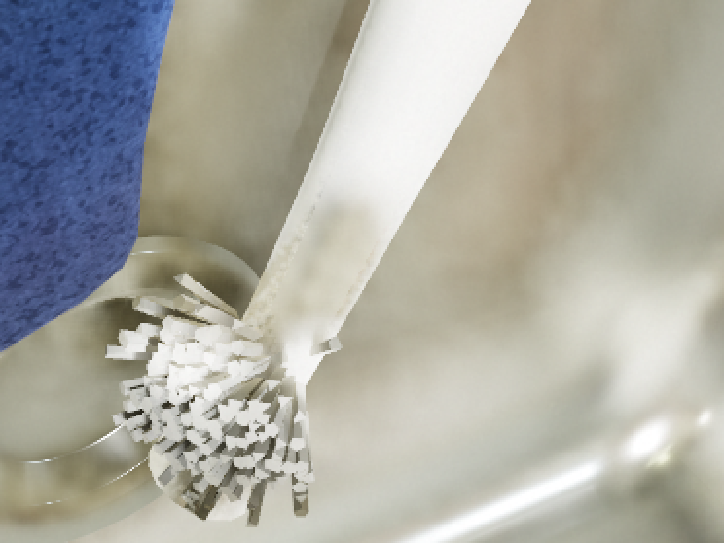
Question: Give the depth of the point at (347, 322) relative to the camera.
A: 26 centimetres B: 41 centimetres
Answer: B

Question: What's the spatial distance between the blue sponge seen at (43, 168) and the point at (347, 322)?
A: 15 centimetres B: 8 centimetres C: 4 centimetres D: 2 centimetres
Answer: A

Question: What distance is the blue sponge seen at (43, 168) from the camera at?
A: 44 centimetres B: 18 centimetres C: 28 centimetres D: 12 centimetres
Answer: C

Question: Guess how far the point at (674, 470) is from the lens.
A: 55 centimetres B: 37 centimetres C: 81 centimetres
Answer: A

Question: The point at (649, 510) is how far from the camera?
A: 37 centimetres B: 54 centimetres C: 25 centimetres D: 80 centimetres
Answer: B

Question: Along the viewing direction, how far away is the point at (709, 248)?
A: 107 centimetres B: 23 centimetres C: 50 centimetres
Answer: C

